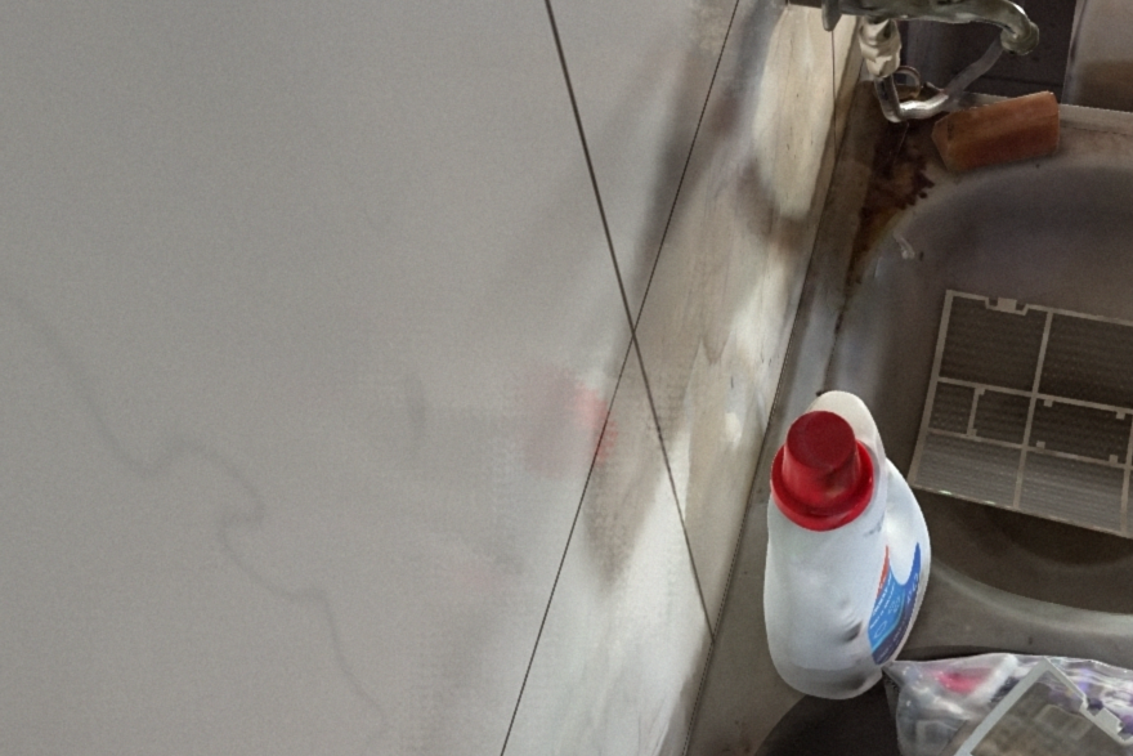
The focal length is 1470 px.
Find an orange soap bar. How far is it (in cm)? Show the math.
Pixel: (957, 142)
Endpoints: (937, 147), (1059, 119)
Apparent span = √((1059 - 937)² + (147 - 119)²) = 125 px
Physical span ≈ 11.1 cm
Depth = focal length × physical span / apparent span = 1470 × 11.1 / 125 = 130.5 cm
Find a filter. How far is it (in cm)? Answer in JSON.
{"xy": [1020, 394], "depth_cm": 140.2}
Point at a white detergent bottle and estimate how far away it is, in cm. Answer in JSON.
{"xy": [825, 604], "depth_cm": 95.4}
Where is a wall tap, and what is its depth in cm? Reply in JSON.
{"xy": [941, 3], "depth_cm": 96.9}
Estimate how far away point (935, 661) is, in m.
1.132
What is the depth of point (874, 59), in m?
1.026
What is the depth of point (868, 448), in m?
0.942
